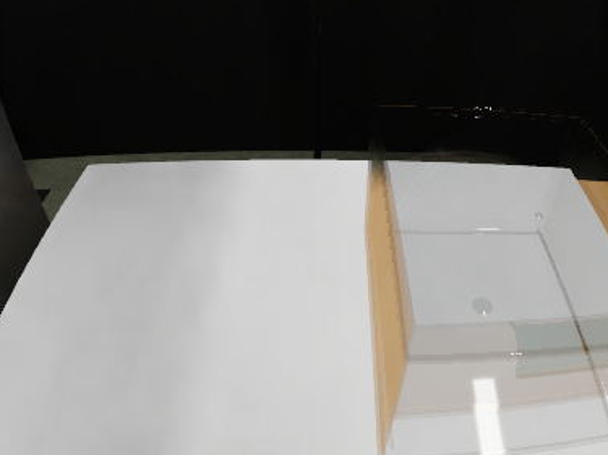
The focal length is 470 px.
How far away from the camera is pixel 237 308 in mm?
319

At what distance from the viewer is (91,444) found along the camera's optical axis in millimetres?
242

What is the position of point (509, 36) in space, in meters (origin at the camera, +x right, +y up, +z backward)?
(0.637, 0.606, -1.305)

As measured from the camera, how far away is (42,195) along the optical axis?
1.592 m

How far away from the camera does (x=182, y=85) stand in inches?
60.01

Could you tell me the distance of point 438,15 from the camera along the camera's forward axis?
4.281ft

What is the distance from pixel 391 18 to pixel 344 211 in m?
1.165

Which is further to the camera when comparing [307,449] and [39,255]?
[39,255]

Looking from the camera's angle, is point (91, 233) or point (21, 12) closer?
point (91, 233)

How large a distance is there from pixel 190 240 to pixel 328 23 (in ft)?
3.915

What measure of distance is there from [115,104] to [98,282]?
143.6 cm

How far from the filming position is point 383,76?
147.6cm

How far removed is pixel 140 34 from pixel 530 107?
130.3 centimetres

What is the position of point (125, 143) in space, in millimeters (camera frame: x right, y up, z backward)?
(-679, 320, -1697)

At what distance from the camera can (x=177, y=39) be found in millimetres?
1413

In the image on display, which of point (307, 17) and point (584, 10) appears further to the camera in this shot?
point (307, 17)

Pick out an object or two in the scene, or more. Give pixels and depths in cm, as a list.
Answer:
- clear plastic box (462, 233): 20.4 cm

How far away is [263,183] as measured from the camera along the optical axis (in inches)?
16.65
